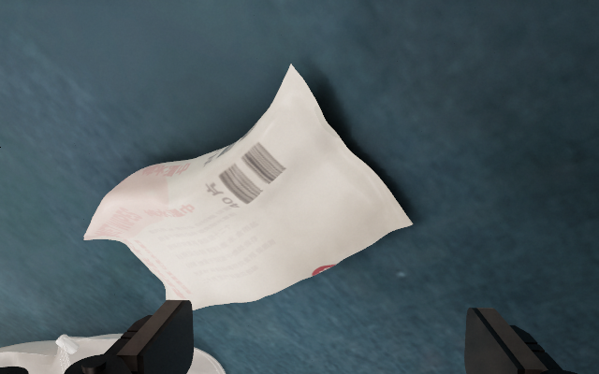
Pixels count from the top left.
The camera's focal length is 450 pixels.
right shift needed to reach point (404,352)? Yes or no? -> Yes
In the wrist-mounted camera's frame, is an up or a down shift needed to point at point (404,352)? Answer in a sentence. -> In the gripper's camera frame, the direction toward point (404,352) is down.
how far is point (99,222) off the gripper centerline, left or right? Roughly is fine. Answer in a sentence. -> The TCP must translate sideways to align with point (99,222), by 5 inches to the left.
